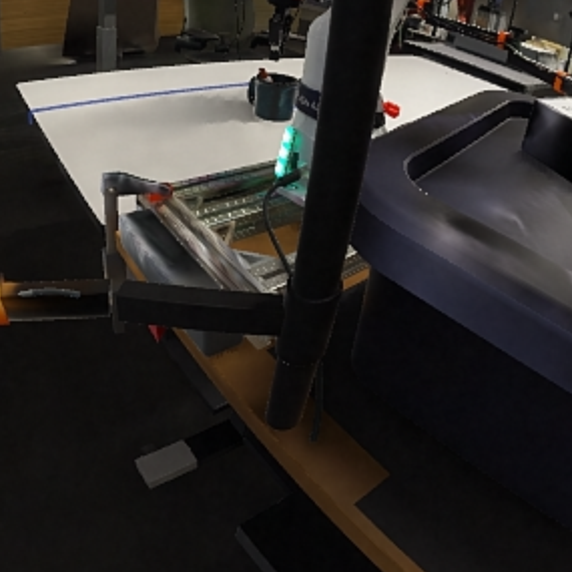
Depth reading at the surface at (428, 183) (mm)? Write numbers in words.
three hundred twenty-three millimetres
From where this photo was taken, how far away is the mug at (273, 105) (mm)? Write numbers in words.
nine hundred thirty-five millimetres
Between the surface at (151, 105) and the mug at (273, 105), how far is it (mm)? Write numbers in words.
two hundred ninety-two millimetres
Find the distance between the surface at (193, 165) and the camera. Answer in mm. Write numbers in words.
seven hundred forty-seven millimetres
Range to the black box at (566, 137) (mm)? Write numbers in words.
three hundred thirty-three millimetres
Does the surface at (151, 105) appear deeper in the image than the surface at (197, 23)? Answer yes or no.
no
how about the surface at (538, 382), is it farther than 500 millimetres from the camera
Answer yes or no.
no
